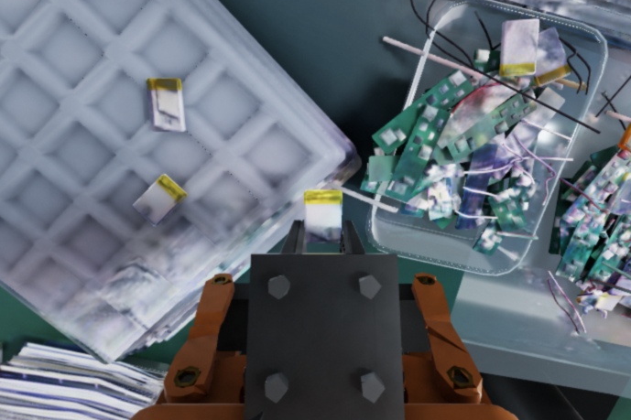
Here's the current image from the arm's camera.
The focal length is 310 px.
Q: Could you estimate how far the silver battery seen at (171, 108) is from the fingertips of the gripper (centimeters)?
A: around 12.4 centimetres
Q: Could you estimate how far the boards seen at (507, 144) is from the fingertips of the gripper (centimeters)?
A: around 14.5 centimetres
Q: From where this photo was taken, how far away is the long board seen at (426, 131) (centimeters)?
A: around 20.0 centimetres
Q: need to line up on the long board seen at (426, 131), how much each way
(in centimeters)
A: 6.6 centimetres to the right, 6.2 centimetres up
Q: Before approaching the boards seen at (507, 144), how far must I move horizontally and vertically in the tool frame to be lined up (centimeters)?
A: 12.9 centimetres to the right, 5.1 centimetres up
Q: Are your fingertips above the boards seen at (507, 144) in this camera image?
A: no
